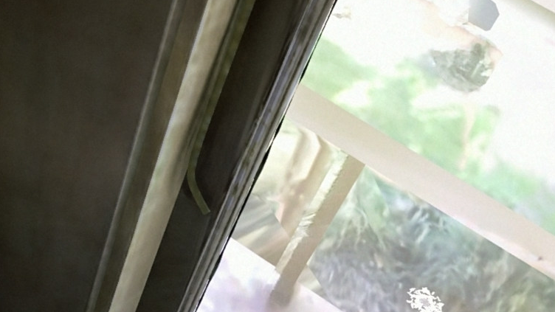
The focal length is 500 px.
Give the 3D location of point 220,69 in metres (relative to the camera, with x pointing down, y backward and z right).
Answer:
(-0.052, -0.309, -0.035)

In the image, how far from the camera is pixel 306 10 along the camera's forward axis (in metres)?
0.291

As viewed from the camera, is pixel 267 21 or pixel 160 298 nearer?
pixel 267 21

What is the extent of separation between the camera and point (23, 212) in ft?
1.233

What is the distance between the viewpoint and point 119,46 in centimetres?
28.4

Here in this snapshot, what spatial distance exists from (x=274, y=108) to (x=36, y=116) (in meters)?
0.152

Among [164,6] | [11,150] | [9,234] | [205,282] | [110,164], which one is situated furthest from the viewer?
[205,282]

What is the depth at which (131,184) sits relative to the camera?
33.2 cm

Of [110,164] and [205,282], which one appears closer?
[110,164]

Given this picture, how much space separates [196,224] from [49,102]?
0.133 metres

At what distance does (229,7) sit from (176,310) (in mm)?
265

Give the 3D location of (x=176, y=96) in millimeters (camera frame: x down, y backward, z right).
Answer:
(-34, -293, -58)

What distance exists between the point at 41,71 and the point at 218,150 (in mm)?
118

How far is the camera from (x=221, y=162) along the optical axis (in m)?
0.355

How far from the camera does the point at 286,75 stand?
317mm

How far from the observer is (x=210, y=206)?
1.226ft

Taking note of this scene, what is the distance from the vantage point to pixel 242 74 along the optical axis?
32.2 cm

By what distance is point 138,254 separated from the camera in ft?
1.241

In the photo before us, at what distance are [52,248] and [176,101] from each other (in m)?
0.166

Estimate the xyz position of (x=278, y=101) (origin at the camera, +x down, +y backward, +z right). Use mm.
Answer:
(-36, -329, 1)

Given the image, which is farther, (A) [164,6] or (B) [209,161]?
(B) [209,161]

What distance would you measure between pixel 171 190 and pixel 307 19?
0.156 meters

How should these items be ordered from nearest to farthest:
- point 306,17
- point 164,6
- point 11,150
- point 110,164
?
point 164,6 < point 306,17 < point 110,164 < point 11,150
